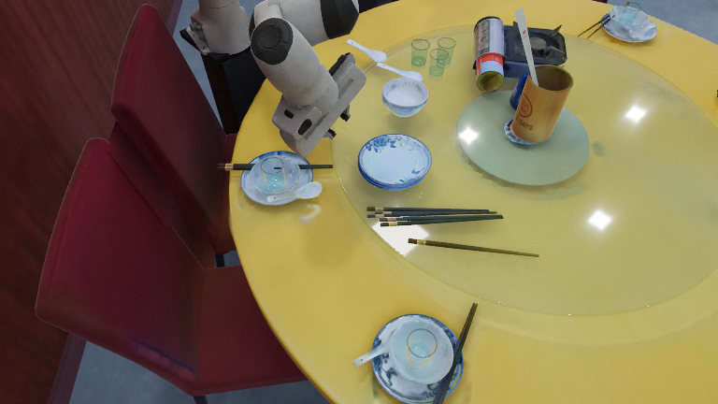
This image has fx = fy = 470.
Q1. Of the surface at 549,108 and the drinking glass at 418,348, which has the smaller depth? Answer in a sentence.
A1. Of the two, the surface at 549,108 and the drinking glass at 418,348, the one nearest the camera is the drinking glass at 418,348.

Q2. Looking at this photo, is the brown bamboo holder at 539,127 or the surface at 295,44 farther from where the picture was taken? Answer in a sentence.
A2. Between the surface at 295,44 and the brown bamboo holder at 539,127, the one that lies farther from the camera is the brown bamboo holder at 539,127.

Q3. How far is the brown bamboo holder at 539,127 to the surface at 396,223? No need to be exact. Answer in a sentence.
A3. In the real scene, the brown bamboo holder at 539,127 and the surface at 396,223 are separated by 42 centimeters, point to point.

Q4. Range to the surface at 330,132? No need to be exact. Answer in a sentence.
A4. From the viewpoint of this photo, the surface at 330,132 is 95 centimeters away.

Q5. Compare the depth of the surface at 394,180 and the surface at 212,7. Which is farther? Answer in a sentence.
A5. Of the two, the surface at 394,180 and the surface at 212,7, the farther is the surface at 212,7.

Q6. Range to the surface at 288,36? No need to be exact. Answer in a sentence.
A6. In camera coordinates, the surface at 288,36 has a depth of 69 centimeters.

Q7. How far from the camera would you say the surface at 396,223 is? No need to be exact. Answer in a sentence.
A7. Looking through the camera, the surface at 396,223 is about 100 centimeters away.

